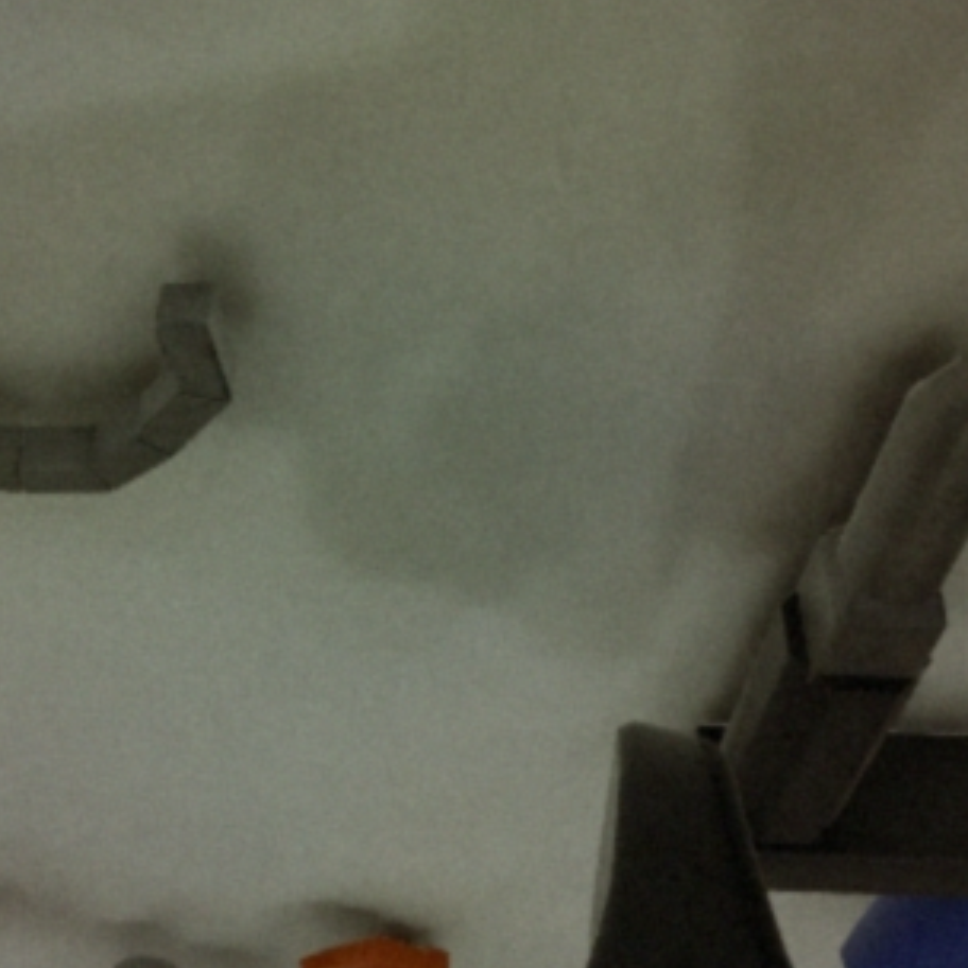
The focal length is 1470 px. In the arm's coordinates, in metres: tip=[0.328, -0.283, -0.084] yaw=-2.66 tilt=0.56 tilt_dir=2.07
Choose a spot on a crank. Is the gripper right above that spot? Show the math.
Crank: at (839, 788)
Going straight down, the gripper lands at: (877, 732)
Error right in the picture ≈ 0.000 m
Error up in the picture ≈ -0.009 m
Picture right, in the arm's axes = (cos(yaw), sin(yaw)) = (cos(-2.66), sin(-2.66)) = (-0.886, -0.463)
Picture up, in the arm's axes = (-sin(yaw), cos(yaw)) = (0.463, -0.886)
Move = error right · picture right + error up · picture up = 0.000 · (-0.886, -0.463) + (-0.009) · (0.463, -0.886) = (-0.004, 0.008) m
New position = tip + move = (0.328, -0.283) + (-0.004, 0.008) = (0.324, -0.275) m
Distance to move = √((-0.004)² + 0.008²) = 0.009 m
Lined up (within 0.02 m)? 0.009 < 0.02, so yes
